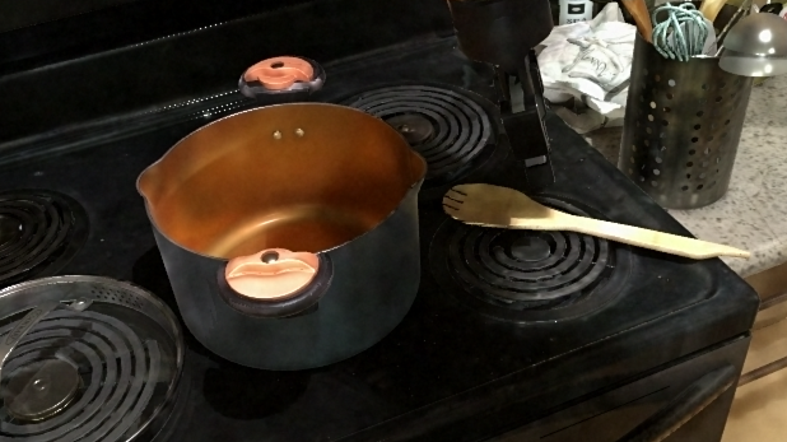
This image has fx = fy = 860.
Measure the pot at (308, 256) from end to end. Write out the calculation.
Actual size ≈ 24.8 cm
Edges: (188, 327), (394, 127)
Size in pixels = √((394 - 188)² + (327 - 127)²) = 287 px
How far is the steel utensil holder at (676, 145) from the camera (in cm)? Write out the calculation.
Actual size ≈ 11.6 cm
Edges: (625, 110), (739, 138)
Size in pixels = √((739 - 625)² + (138 - 110)²) = 117 px
Depth = focal length × actual size / size in pixels = 860 × 11.6 / 117 = 85.3 cm
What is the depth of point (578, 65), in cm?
107.3
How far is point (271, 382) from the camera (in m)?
0.71
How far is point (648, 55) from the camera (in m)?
0.82
